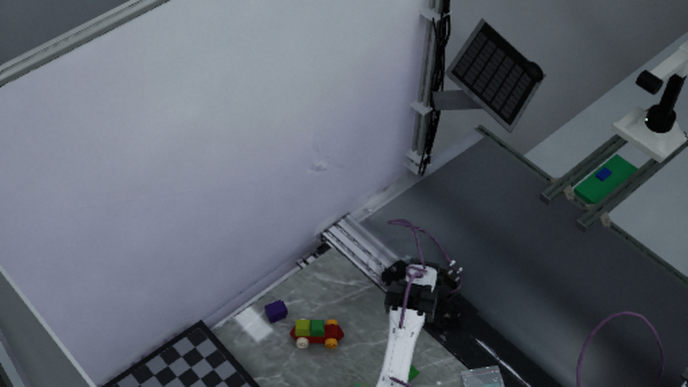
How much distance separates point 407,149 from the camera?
2.35 meters

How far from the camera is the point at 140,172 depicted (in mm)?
1671

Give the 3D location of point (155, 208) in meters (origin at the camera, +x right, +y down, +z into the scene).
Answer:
(-0.363, 0.030, 1.767)

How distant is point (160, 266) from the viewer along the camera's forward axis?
6.230ft

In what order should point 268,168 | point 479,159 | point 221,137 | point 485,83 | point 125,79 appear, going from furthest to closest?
1. point 479,159
2. point 485,83
3. point 268,168
4. point 221,137
5. point 125,79

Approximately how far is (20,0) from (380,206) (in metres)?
1.18

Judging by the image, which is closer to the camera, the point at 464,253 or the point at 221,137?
the point at 221,137

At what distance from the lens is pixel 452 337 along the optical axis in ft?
6.82

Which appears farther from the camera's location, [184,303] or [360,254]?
[360,254]

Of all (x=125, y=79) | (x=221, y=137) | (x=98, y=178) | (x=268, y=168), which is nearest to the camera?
(x=125, y=79)

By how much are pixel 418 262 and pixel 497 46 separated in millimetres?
562

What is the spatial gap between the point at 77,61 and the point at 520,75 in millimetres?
1116

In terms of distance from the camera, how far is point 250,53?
168.4 cm

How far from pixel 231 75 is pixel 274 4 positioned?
0.15m

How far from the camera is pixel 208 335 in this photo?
2055 millimetres

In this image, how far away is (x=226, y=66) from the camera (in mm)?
1660

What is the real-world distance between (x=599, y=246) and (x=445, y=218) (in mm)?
380

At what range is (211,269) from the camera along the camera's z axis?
2.05 meters

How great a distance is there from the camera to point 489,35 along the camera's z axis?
217.1 centimetres

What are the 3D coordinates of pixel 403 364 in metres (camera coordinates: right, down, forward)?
(0.107, 0.308, 1.649)

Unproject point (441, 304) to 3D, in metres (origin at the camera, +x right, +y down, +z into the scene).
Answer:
(0.223, 0.254, 2.107)

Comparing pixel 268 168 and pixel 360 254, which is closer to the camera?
pixel 268 168

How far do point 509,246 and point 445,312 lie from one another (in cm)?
26.6
